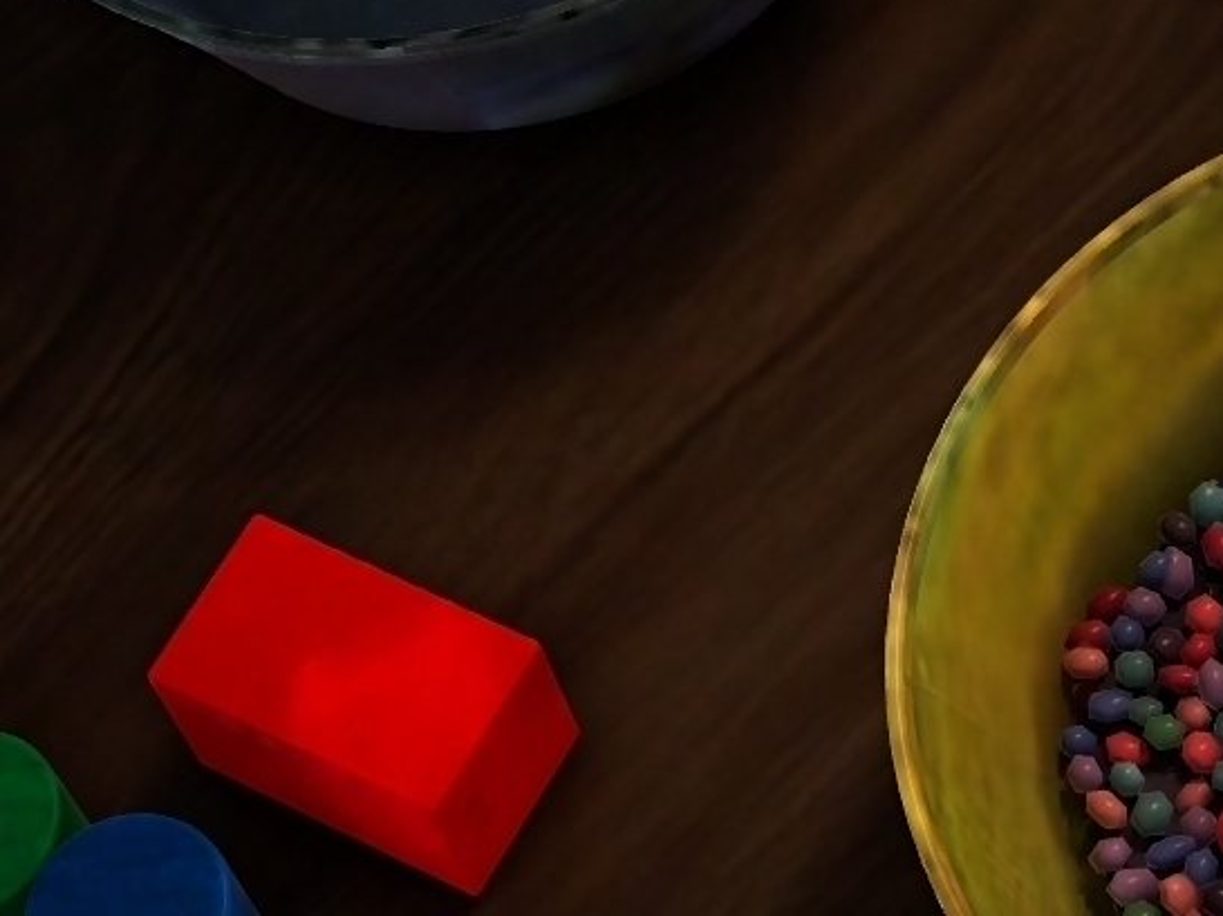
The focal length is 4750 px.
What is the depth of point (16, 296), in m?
0.783
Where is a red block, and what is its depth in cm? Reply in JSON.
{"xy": [343, 728], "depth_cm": 69.9}
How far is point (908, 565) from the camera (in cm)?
65.8
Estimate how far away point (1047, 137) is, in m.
0.769
